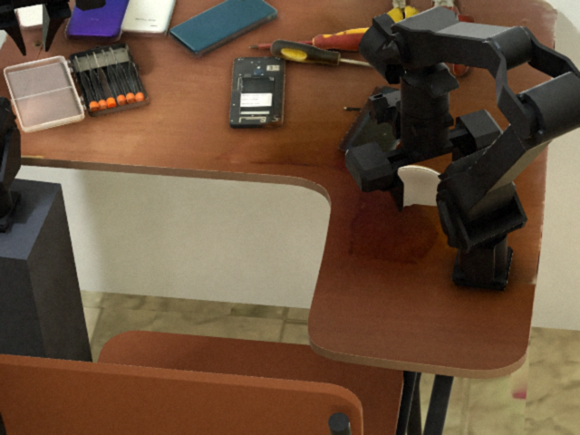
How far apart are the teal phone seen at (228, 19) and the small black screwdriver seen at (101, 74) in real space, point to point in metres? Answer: 0.20 m
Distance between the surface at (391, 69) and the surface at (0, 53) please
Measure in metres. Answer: 0.65 m
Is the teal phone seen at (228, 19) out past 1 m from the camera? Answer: yep
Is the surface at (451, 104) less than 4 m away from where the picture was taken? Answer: yep
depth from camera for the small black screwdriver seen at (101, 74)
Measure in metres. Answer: 2.54 m
